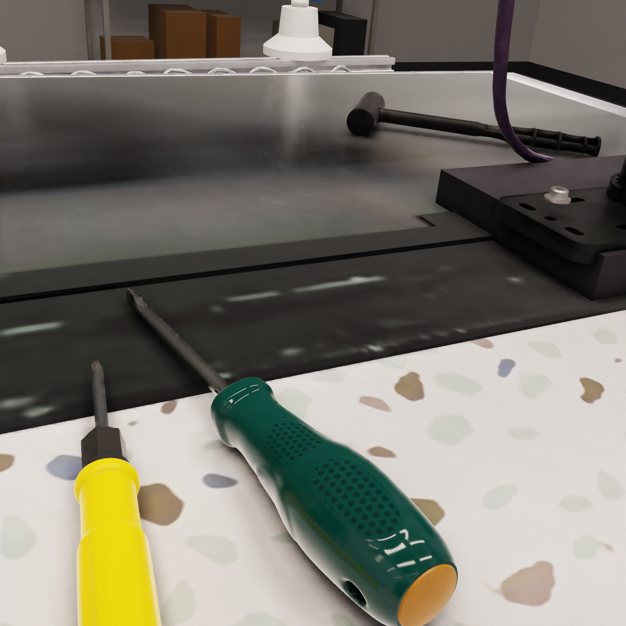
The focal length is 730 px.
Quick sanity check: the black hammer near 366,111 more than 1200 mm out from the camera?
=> Nope
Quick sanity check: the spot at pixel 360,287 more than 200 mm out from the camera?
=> Yep
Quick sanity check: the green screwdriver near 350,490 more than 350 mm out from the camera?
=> Nope
